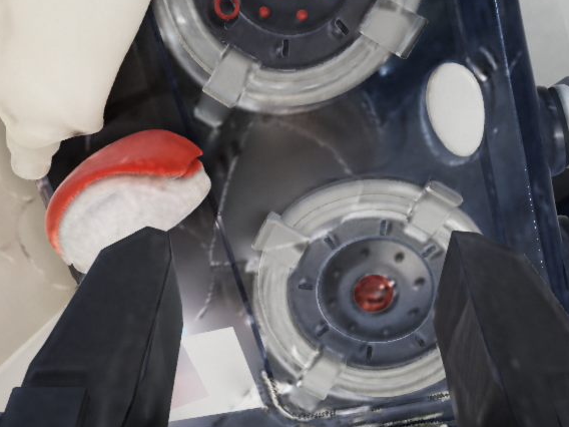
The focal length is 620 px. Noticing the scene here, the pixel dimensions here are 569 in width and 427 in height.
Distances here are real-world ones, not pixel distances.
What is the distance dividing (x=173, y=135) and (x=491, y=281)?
12.5 centimetres

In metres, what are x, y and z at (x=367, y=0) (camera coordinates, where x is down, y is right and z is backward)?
(-0.064, 0.025, -0.186)

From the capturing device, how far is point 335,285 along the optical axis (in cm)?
21.4

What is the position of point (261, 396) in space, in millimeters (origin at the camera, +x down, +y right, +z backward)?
(71, -9, -240)

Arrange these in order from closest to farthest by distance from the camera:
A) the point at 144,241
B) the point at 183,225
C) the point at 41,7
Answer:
the point at 144,241, the point at 41,7, the point at 183,225

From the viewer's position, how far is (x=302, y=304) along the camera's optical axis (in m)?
0.221

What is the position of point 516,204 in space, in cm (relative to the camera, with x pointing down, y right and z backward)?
(-0.3, 7.5, -20.2)

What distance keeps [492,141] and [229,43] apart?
89 millimetres

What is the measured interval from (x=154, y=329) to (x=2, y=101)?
121 millimetres

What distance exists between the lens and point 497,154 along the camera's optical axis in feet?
0.649

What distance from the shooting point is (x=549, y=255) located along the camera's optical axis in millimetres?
205

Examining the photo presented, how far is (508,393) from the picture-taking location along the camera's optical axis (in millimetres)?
89

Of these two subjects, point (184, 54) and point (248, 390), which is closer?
point (184, 54)

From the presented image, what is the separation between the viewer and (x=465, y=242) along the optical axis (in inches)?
4.38

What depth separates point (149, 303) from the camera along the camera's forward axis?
0.335 feet

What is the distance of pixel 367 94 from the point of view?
197mm

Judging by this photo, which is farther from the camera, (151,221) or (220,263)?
(220,263)

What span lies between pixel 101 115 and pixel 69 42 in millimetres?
36

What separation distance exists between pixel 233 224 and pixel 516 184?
0.311ft

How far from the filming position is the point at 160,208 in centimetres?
19.4

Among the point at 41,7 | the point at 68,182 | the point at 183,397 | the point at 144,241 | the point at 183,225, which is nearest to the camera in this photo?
the point at 144,241

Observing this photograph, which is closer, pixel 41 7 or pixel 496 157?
pixel 41 7
